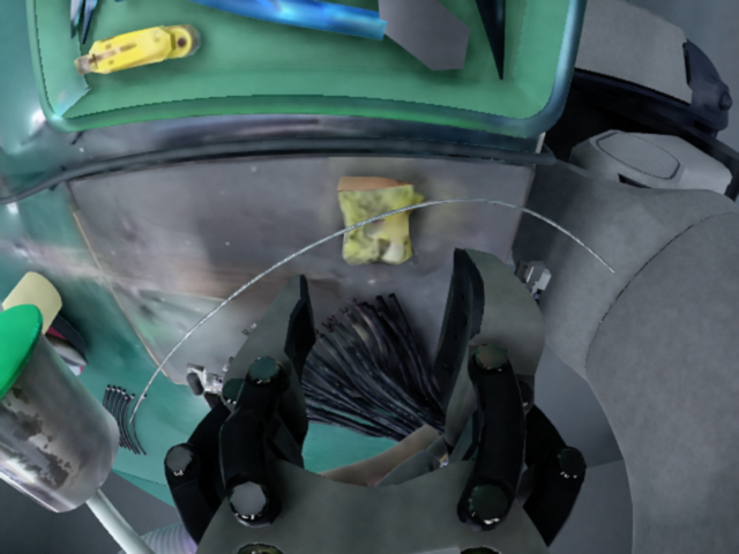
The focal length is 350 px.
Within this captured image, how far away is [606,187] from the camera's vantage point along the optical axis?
0.756 ft

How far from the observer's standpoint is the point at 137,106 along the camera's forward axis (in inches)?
4.19

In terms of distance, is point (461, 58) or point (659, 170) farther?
point (659, 170)

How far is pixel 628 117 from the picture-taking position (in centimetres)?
46.9

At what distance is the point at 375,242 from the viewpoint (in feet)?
0.52

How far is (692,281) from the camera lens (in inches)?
6.29

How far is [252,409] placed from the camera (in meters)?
0.07

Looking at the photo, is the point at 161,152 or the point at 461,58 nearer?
the point at 461,58

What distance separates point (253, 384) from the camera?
0.08 metres

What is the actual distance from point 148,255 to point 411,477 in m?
0.18

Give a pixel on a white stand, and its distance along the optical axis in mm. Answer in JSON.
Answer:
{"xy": [132, 538], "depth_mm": 91}

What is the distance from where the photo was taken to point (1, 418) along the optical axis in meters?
0.06

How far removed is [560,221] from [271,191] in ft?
0.80

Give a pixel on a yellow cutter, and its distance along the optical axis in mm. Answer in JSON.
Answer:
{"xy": [161, 42], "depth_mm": 99}

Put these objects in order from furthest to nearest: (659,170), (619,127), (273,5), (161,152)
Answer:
(619,127)
(659,170)
(161,152)
(273,5)

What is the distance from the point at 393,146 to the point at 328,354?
151 millimetres

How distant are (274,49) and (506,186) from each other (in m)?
0.12

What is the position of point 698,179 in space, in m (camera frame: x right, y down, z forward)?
(0.402, -0.119, 0.288)

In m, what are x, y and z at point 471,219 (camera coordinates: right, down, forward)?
(0.049, -0.028, 0.164)
